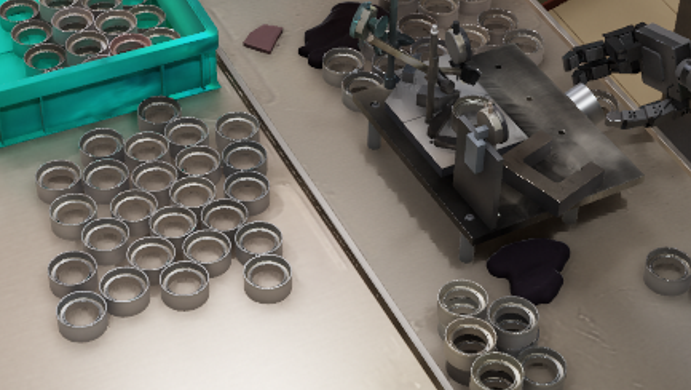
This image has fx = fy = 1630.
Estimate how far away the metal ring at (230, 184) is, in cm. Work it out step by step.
Actual span ≈ 7.0 cm
Opposite edges: (223, 194), (269, 194)
Span in pixels = 269 - 223 = 46 px
Depth = focal length · actual span / span in pixels = 1630 · 7.0 / 46 = 248.0 cm
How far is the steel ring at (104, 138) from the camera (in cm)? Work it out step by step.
Actual span ≈ 6.9 cm
Opposite edges: (80, 149), (124, 143)
Span in pixels = √((124 - 80)² + (149 - 143)²) = 44 px
Depth = focal length · actual span / span in pixels = 1630 · 6.9 / 44 = 255.6 cm
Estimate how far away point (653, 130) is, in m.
2.63
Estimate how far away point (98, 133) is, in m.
2.57
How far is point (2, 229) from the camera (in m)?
2.44
